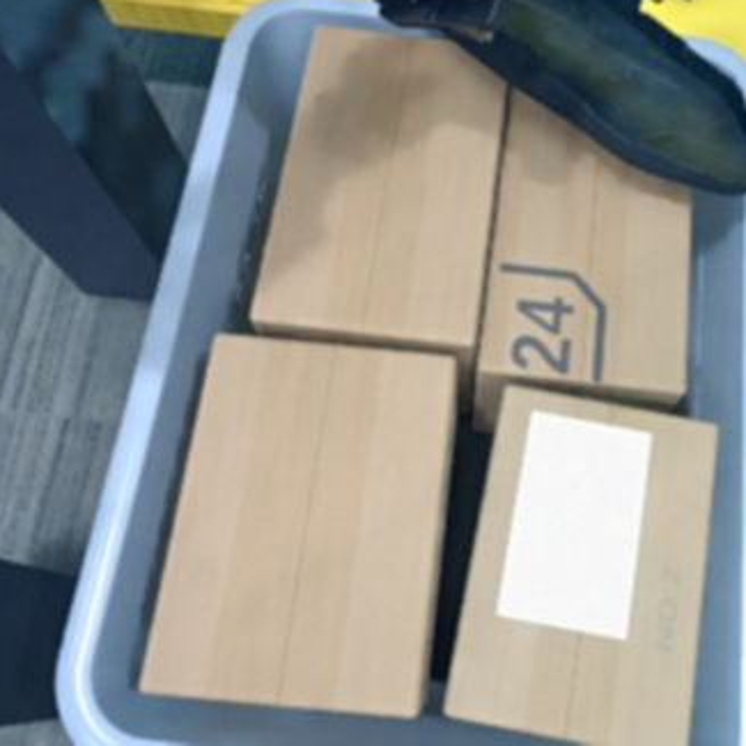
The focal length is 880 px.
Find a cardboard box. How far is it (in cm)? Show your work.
Location: (278, 616)
Edges: (281, 706), (320, 342)
Span in pixels = √((320 - 281)² + (706 - 342)²) = 366 px
Real span ≈ 22.6 cm
Depth = focal length · real span / span in pixels = 880 · 22.6 / 366 = 54.3 cm
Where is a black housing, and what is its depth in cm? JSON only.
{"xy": [556, 40], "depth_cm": 69.7}
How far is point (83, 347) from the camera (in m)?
1.137
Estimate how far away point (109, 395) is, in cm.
111.6
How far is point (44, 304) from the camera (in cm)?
115.5
